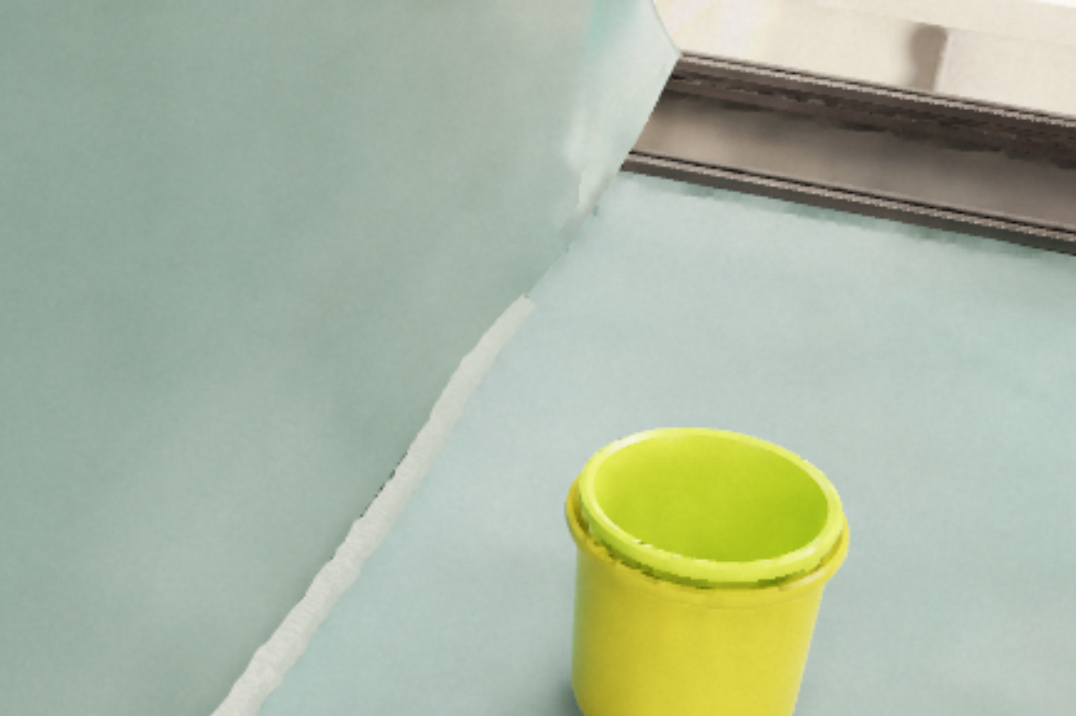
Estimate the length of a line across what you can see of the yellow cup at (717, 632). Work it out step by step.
True size ≈ 7.1 cm
Edge pixels: (574, 610), (809, 646)
Apparent size = √((809 - 574)² + (646 - 610)²) = 238 px
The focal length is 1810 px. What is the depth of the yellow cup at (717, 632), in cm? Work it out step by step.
Distance from the camera = focal length × true size / apparent size = 1810 × 7.1 / 238 = 54.0 cm
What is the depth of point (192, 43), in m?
0.560
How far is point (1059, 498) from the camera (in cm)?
69.2
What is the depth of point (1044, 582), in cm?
64.1
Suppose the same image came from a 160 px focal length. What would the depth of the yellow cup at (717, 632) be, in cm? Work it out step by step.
Distance from the camera = focal length × true size / apparent size = 160 × 7.1 / 238 = 4.8 cm
